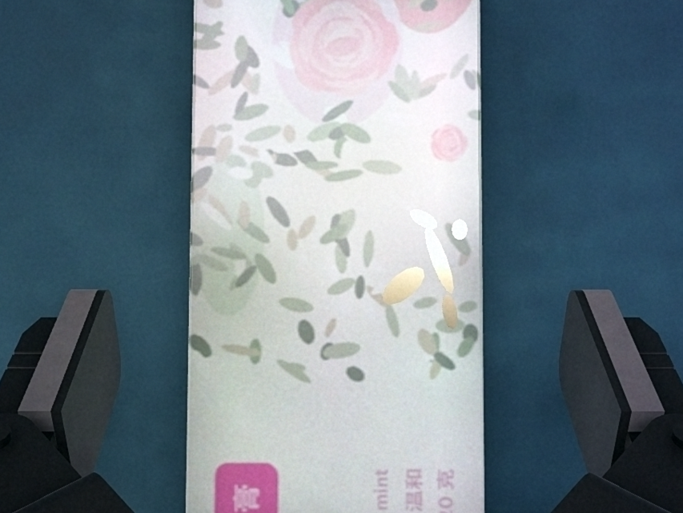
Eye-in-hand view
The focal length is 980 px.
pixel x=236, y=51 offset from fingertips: Left: 2.0 cm, up: 4.3 cm, forward: 2.8 cm
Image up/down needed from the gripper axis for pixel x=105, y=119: Up
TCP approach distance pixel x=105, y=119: 6.2 cm
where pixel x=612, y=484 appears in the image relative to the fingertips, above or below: Below
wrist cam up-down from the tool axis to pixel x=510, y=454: Down: 5.1 cm
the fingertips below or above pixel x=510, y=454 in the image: Above
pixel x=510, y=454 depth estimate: 23.1 cm
